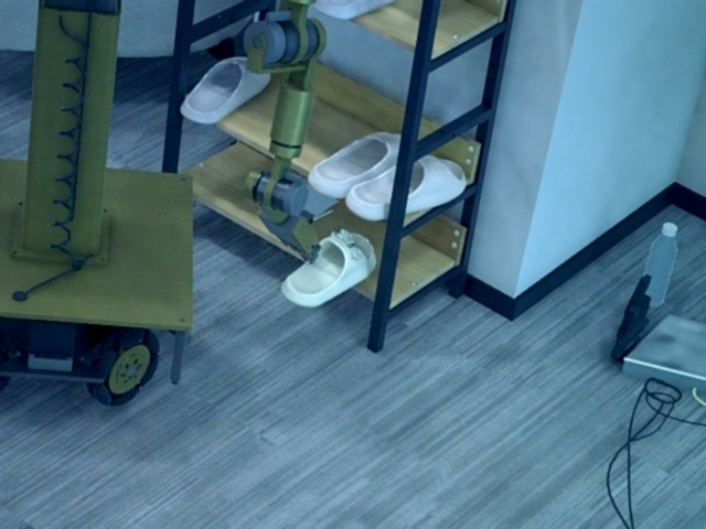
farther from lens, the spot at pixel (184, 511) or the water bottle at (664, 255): water bottle at (664, 255)
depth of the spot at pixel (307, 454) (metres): 4.29
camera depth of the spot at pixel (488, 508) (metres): 4.24
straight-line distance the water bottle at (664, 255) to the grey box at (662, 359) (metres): 0.26
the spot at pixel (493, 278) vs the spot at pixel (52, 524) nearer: spot at pixel (52, 524)
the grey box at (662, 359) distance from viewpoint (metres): 4.63
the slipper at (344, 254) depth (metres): 4.45
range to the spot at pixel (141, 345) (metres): 4.25
